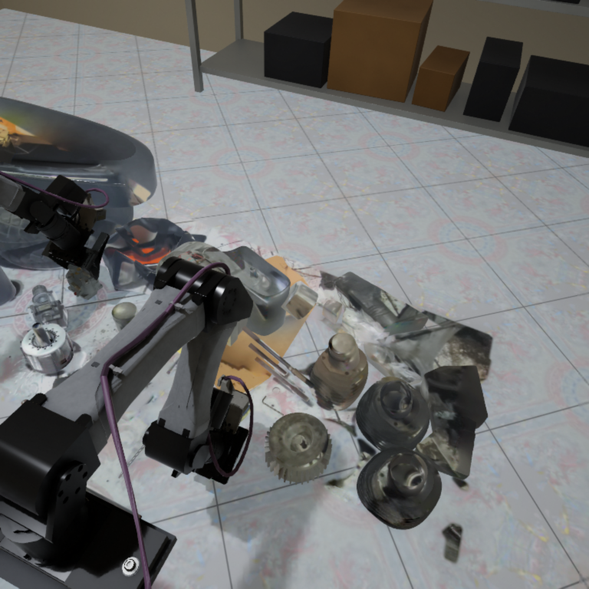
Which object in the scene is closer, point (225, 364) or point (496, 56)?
point (225, 364)

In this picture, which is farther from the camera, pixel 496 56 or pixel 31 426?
pixel 496 56

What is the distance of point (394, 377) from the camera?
1.018m

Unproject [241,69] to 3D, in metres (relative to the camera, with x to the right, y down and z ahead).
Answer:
(-0.231, -0.974, 2.032)

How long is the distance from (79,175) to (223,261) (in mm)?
491

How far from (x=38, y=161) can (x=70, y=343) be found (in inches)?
17.79

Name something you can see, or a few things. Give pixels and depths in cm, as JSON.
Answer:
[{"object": "grey carburetor", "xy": [37, 311], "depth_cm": 111.2}, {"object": "grey finned flywheel", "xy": [290, 451], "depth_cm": 88.8}, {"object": "brown ribbed metal cylinder", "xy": [333, 383], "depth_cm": 100.2}, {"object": "silver cylindrical machine component", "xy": [50, 345], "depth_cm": 102.8}]

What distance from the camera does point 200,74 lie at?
2063mm

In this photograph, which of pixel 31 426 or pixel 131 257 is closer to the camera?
pixel 31 426

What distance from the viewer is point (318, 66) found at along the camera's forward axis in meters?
1.868

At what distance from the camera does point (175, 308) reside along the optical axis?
0.525 meters

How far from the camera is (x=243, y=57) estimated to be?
2130 mm

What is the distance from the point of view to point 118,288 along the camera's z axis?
4.060 feet

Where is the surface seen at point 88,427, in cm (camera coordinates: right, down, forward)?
(-18.0, 11.6, 41.1)

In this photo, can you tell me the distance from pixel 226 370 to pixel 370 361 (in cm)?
33.8

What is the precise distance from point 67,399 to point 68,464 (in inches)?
2.41

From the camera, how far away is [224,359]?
1104 mm

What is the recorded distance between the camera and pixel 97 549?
45.5cm
